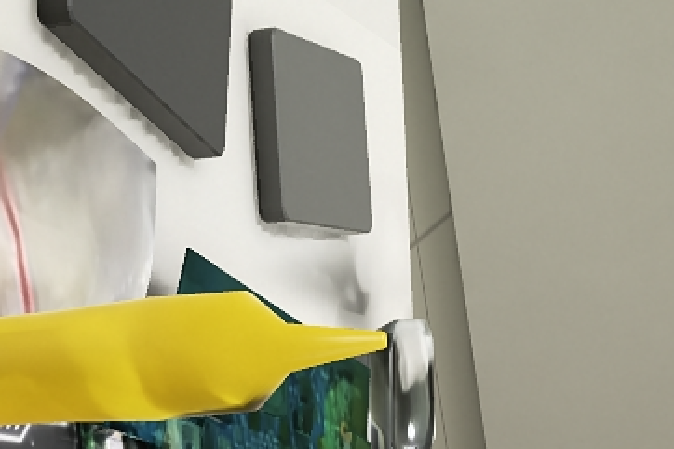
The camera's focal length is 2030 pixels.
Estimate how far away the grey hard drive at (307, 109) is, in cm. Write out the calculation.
Physical size ≈ 8.2 cm
Opposite edges: (303, 39), (316, 230)
Apparent size = √((316 - 303)² + (230 - 39)²) = 191 px
Distance = focal length × physical size / apparent size = 2030 × 8.2 / 191 = 87.2 cm
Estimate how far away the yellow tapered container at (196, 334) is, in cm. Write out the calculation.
Physical size ≈ 2.9 cm
Opposite edges: (100, 303), (108, 420)
Apparent size = √((108 - 100)² + (420 - 303)²) = 117 px
Distance = focal length × physical size / apparent size = 2030 × 2.9 / 117 = 50.3 cm
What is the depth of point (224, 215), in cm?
80.1
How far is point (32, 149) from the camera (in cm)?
63.1
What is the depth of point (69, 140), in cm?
65.7
